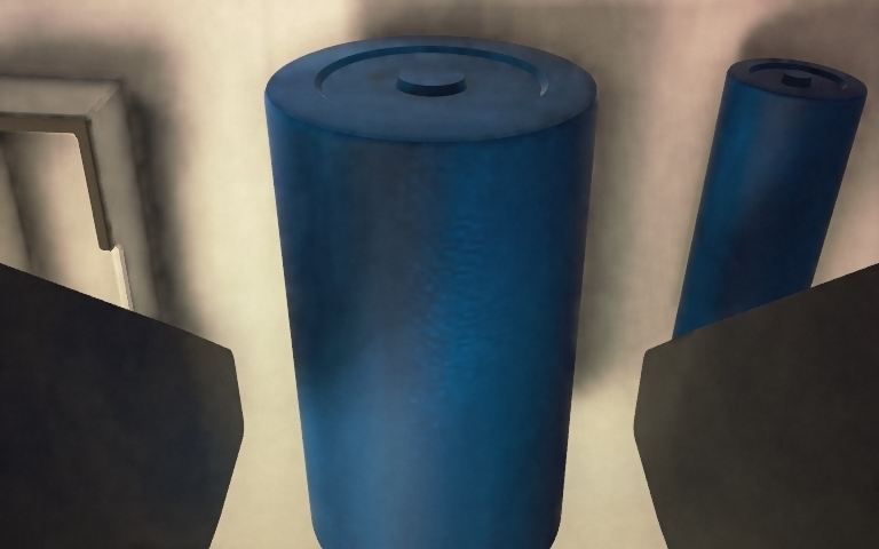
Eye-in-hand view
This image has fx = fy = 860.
<question>Shift needed to aim at the thin blue cylinder located at 775,122, excluding any forward motion? Use a full sentence.</question>
<answer>For a straight-on approach to the thin blue cylinder located at 775,122, shift the end effector 3.5 centimetres right and 2.7 centimetres up.</answer>
<question>what move, relative to the hand itself, reaches the spot at pixel 104,100
Use a full sentence.</question>
<answer>The displacement from the fingertips to the spot at pixel 104,100 in the end-effector frame is 3.7 centimetres left, 2.7 centimetres up and 1.7 centimetres forward.</answer>
<question>Horizontal alignment with the spot at pixel 614,459 requires moving which way, left or right? Use a full sentence.</question>
<answer>Measured against the claw, the spot at pixel 614,459 lies right.</answer>
